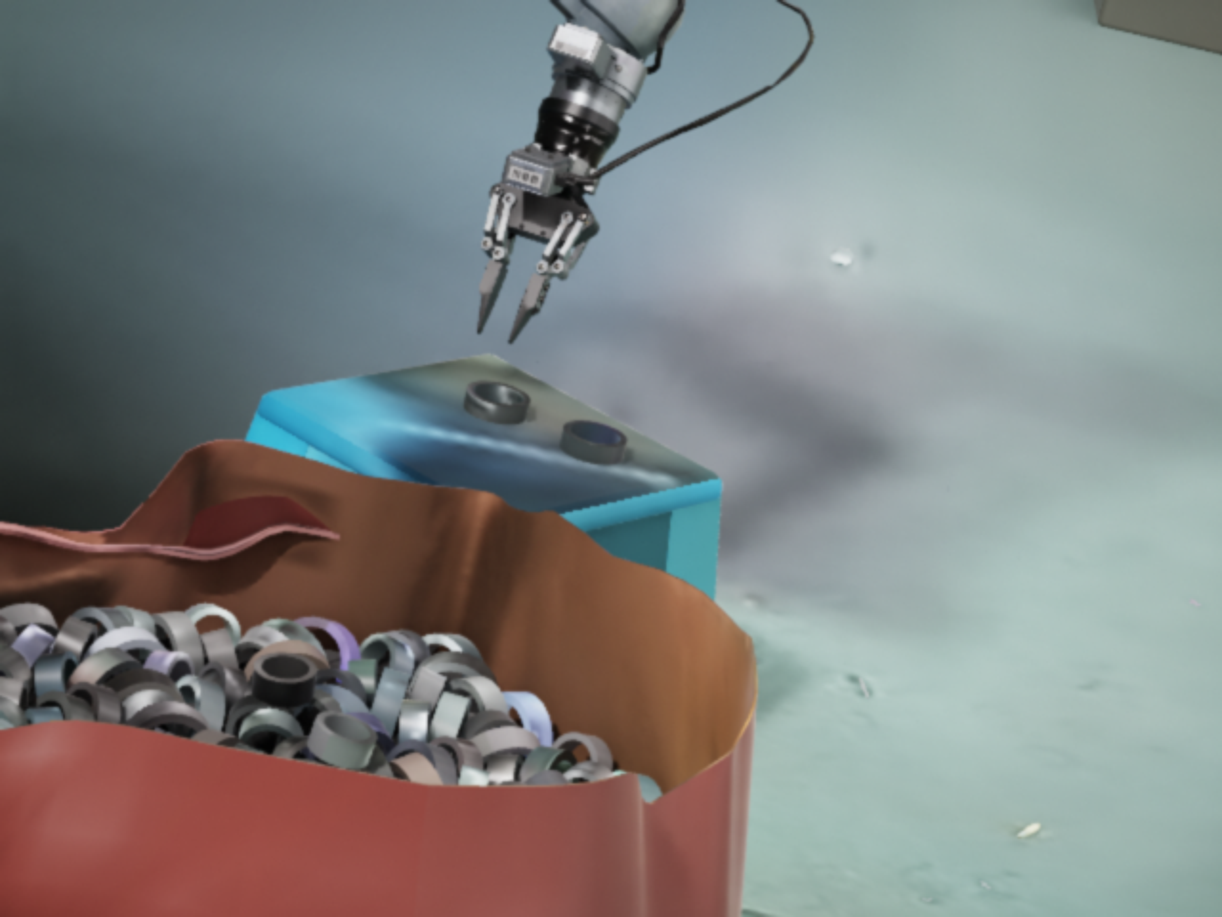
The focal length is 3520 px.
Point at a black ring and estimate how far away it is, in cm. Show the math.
Pixel: (285, 684)
Endpoints: (252, 679), (316, 679)
Apparent size = 316 - 252 = 64 px
Real size: about 3.6 cm
Depth = focal length * real size / apparent size = 3520 * 3.6 / 64 = 198.0 cm
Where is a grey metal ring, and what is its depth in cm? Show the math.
Pixel: (512, 411)
Endpoints: (466, 396), (528, 409)
Apparent size = sqrt((528 - 466)^2 + (409 - 396)^2) = 63 px
Real size: about 5.1 cm
Depth = focal length * real size / apparent size = 3520 * 5.1 / 63 = 285.0 cm
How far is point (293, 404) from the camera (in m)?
2.781
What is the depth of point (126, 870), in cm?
152.3
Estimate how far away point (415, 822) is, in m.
1.557
